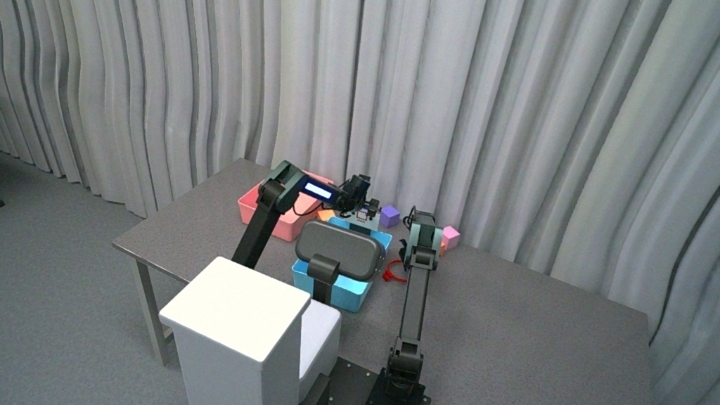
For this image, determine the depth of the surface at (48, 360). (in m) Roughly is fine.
Approximately 2.1 m.
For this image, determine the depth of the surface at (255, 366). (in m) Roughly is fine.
Approximately 0.7 m.
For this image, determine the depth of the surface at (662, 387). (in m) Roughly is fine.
Approximately 1.8 m.
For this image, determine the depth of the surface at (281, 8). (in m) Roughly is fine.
Approximately 1.7 m.
